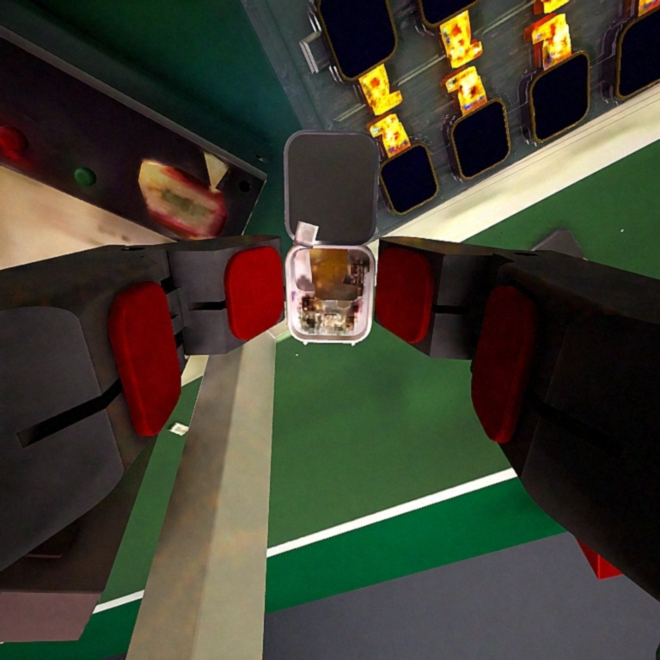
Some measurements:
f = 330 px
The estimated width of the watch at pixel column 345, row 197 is 31 mm.
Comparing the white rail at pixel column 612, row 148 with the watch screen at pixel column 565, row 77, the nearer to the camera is the watch screen.
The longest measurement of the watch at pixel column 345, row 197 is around 84 mm.
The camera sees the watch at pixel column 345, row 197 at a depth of 123 mm.
